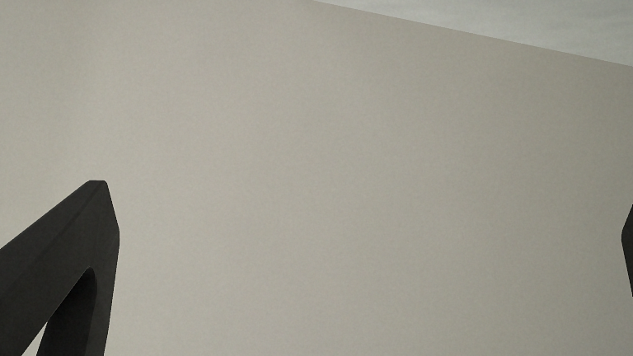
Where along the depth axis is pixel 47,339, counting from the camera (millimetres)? Somewhere near 112 millimetres.
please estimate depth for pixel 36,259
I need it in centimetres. Somewhere near 9.3 centimetres.
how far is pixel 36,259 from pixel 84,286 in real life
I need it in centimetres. I'd say 2.3 centimetres.
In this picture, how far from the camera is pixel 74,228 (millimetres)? Depth: 105 millimetres.
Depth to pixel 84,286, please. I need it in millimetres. About 115 millimetres from the camera.
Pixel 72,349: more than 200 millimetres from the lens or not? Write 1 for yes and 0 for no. 0
